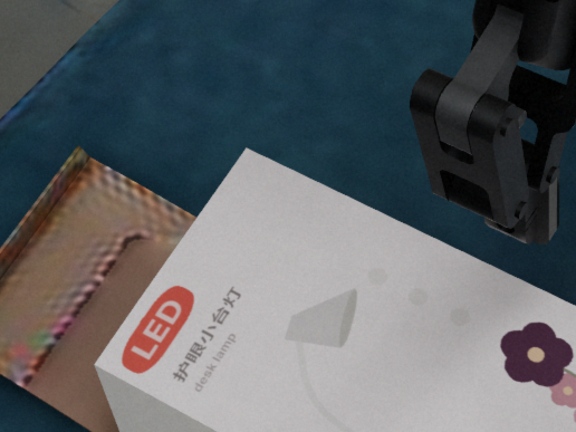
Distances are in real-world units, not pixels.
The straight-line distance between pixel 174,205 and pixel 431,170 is 9.3 inches.
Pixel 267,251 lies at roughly 21.6 inches from the camera.
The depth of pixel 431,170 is 16.8 inches.
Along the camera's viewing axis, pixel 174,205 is 25.5 inches out.
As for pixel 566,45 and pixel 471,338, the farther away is pixel 471,338.
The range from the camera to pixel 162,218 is 25.4 inches.
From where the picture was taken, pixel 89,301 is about 24.7 inches away.
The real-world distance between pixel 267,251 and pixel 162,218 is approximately 4.2 inches.
